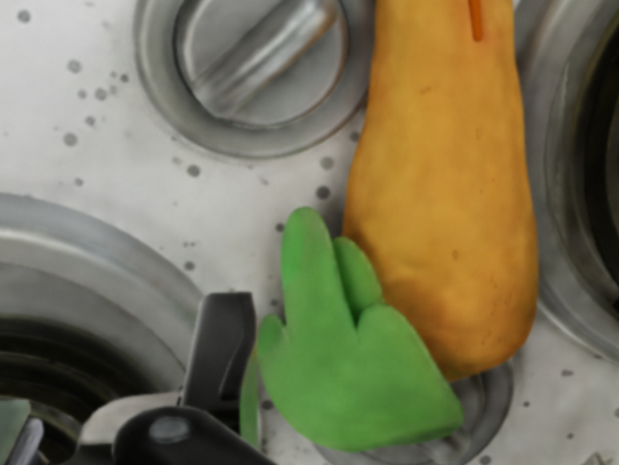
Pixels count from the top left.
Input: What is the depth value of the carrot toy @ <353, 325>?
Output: About 226mm.
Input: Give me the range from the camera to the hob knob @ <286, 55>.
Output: About 216mm.
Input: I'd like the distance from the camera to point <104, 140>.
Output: About 240mm.
